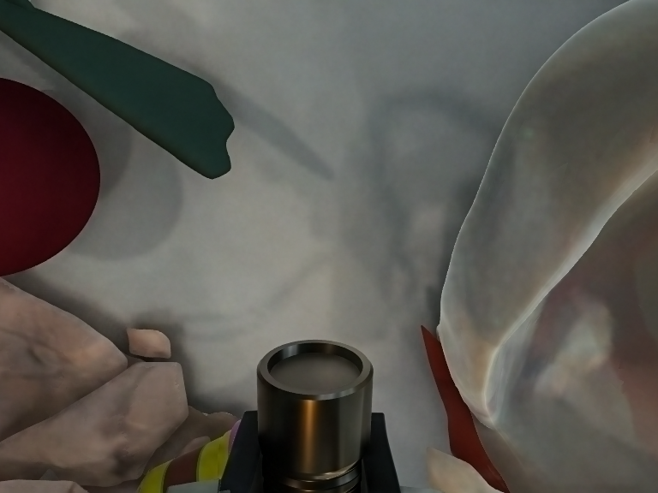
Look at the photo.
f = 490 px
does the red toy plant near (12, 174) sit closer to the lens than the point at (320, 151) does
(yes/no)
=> Yes.
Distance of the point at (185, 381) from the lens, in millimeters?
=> 239
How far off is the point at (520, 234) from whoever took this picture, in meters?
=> 0.123
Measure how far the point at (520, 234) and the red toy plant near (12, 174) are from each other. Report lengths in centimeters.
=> 14.8
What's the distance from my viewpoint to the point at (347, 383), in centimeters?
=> 10.9
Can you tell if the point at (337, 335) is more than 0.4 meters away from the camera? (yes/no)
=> No.
